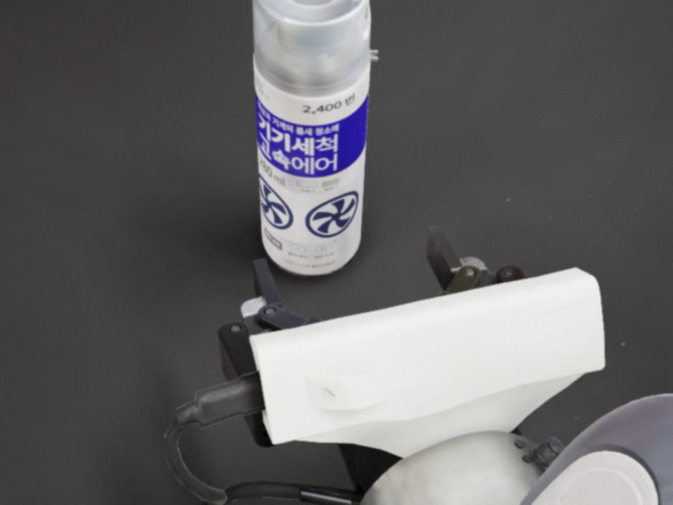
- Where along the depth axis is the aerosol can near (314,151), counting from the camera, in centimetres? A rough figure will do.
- Roughly 69 cm.
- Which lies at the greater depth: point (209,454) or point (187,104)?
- Point (187,104) sits farther back.
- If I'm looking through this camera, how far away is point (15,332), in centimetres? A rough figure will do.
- That's 77 cm.
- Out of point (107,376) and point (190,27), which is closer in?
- The nearer one is point (107,376).
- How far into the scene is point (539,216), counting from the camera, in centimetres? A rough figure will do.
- 82 cm, roughly.
